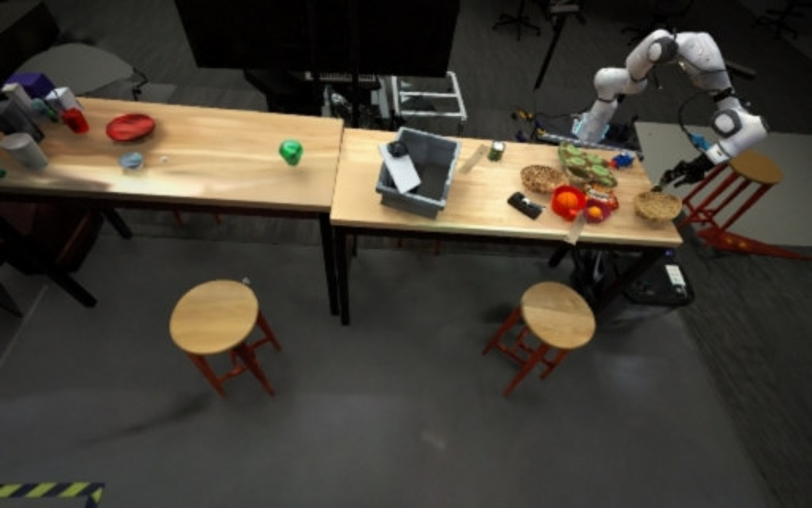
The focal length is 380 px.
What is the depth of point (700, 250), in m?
2.998
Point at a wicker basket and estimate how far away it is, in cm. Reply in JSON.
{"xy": [654, 211], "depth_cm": 172.9}
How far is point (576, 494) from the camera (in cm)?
192.4
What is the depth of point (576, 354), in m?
2.375
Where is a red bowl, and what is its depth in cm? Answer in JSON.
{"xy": [562, 208], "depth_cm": 160.4}
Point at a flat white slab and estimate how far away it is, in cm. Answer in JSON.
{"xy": [409, 178], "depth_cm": 157.2}
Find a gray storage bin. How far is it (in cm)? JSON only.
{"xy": [446, 153], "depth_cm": 166.9}
